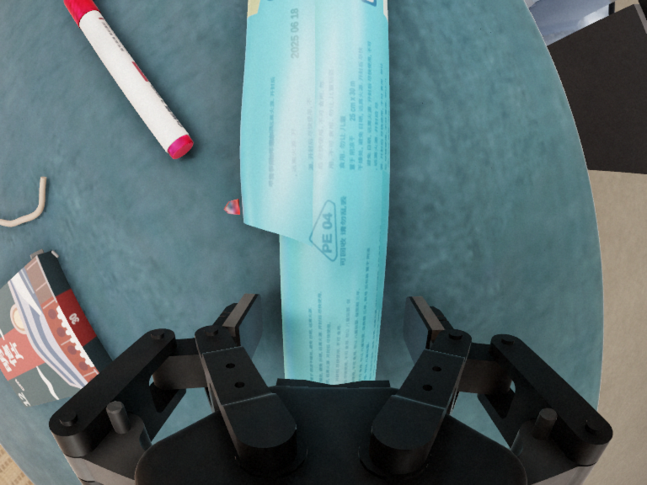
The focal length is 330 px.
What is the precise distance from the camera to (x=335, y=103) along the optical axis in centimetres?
10.6

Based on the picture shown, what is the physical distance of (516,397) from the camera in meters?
0.079

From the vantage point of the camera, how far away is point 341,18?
99mm

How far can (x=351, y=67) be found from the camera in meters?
0.103

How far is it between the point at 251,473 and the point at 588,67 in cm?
36.8

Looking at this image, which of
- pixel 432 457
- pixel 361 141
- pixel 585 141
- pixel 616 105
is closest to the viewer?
pixel 432 457

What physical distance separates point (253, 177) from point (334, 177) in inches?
1.21

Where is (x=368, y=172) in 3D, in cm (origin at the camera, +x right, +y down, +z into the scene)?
(1.6, -2.5, 11.4)

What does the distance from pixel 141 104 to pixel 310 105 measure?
0.298ft

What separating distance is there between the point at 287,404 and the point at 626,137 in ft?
1.098

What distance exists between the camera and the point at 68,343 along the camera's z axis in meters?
0.163

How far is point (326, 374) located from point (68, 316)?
0.166m

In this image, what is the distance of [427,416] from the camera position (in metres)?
0.057

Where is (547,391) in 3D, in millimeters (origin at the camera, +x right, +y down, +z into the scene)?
(61, 40, 69)

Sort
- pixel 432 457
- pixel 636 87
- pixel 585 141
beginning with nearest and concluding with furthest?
pixel 432 457 → pixel 636 87 → pixel 585 141

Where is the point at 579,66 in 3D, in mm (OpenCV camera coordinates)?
(246, -169, 218)

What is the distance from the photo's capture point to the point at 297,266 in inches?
4.85

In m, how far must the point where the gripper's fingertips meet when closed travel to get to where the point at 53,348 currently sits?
0.195

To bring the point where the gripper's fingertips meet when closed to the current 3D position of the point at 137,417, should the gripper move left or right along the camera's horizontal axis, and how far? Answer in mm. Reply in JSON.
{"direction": "left", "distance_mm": 54}

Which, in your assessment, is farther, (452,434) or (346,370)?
(346,370)

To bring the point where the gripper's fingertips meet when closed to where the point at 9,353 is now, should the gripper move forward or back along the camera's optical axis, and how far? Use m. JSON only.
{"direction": "forward", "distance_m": 0.021}

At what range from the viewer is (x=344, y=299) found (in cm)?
12.2

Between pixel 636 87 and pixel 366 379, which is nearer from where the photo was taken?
pixel 366 379

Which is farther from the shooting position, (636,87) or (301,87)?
(636,87)

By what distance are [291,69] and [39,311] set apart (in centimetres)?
21.5

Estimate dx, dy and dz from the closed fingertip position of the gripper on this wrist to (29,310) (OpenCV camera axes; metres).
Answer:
(-0.207, 0.013, 0.009)

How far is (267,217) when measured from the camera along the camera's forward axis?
0.389 feet
